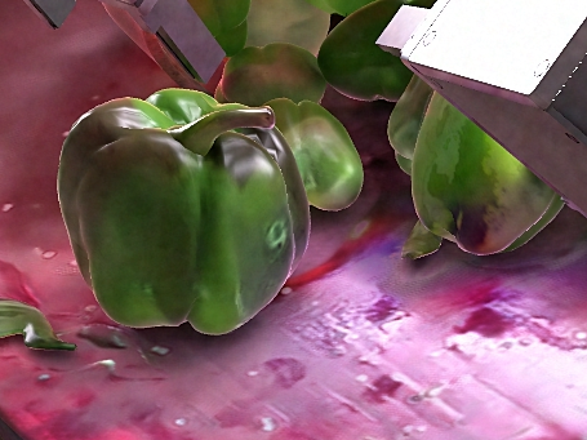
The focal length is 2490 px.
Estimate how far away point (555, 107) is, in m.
0.637
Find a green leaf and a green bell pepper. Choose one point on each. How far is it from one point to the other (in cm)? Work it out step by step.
Green leaf: at (8, 320), depth ≈ 111.3 cm
Green bell pepper: at (158, 198), depth ≈ 104.1 cm
Gap across the image ≈ 8.4 cm
Depth gap = 111.3 − 104.1 = 7.2 cm
Straight-line distance = √(gap across the image² + depth gap²) = √(8.4² + 7.2²) = 11.1 cm
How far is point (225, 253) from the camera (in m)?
1.051
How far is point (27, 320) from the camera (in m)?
1.111
